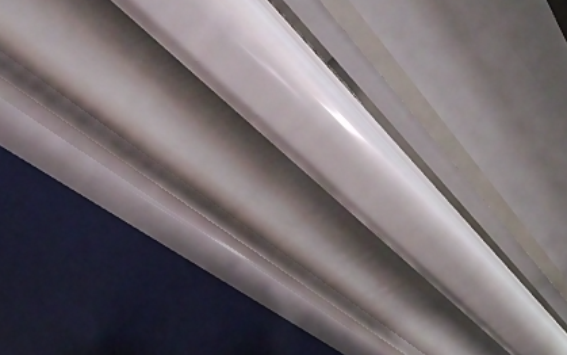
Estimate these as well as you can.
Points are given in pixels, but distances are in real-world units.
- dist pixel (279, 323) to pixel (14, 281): 5.0 cm
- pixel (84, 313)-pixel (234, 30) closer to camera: pixel (234, 30)
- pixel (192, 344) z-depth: 7.5 cm
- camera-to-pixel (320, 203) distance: 7.4 cm
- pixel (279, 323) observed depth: 7.4 cm
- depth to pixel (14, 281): 5.7 cm
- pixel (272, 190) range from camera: 7.0 cm
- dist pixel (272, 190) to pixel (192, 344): 3.7 cm
